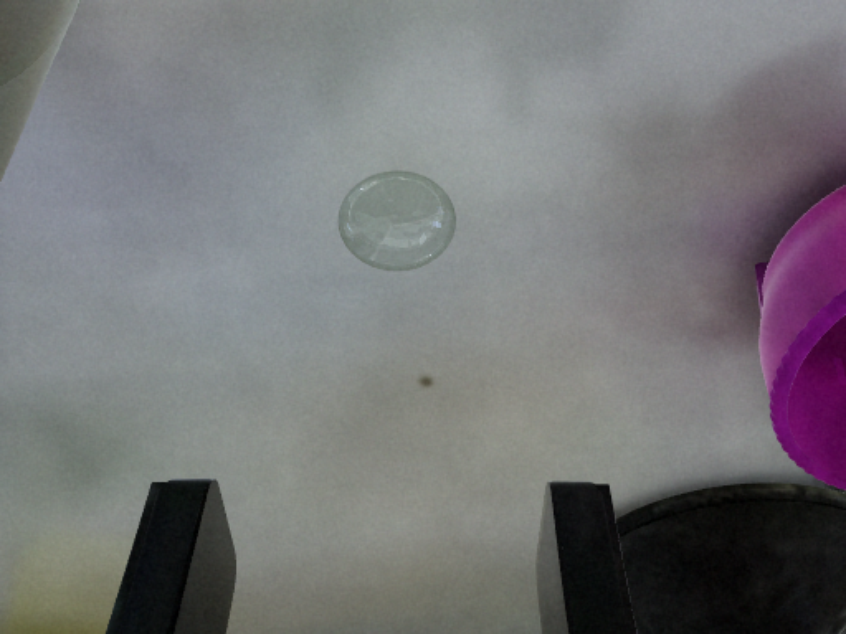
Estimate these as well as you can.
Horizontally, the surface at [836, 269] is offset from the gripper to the right.
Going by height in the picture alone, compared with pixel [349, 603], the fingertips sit higher.
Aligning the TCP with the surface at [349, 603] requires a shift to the left.
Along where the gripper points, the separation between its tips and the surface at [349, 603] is 2.5 in.
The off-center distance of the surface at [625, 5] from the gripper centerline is 1.4 in to the right.
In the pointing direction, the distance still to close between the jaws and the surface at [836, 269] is 1.4 in.
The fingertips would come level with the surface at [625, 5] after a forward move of 2.5 in.
